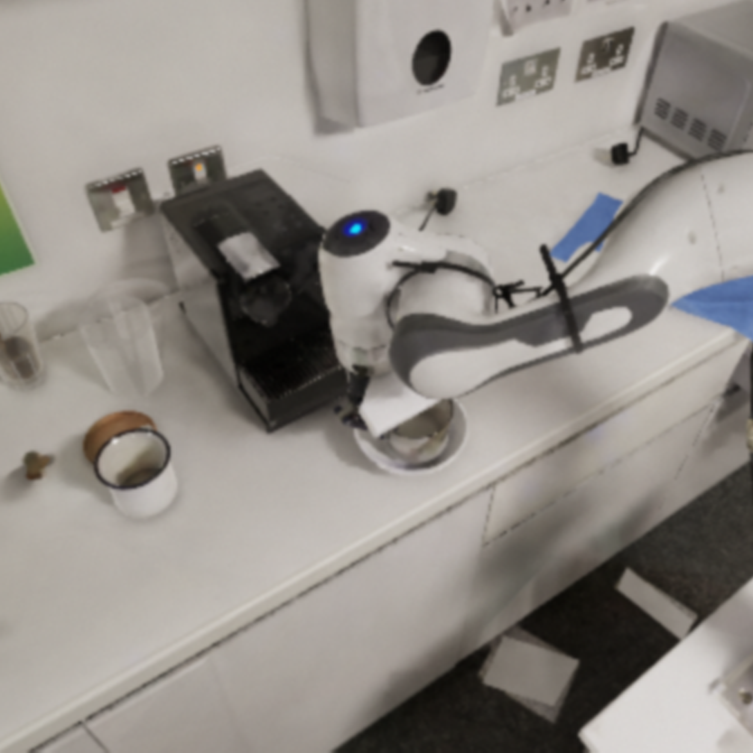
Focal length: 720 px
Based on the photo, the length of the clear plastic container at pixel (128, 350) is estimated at 153 mm.
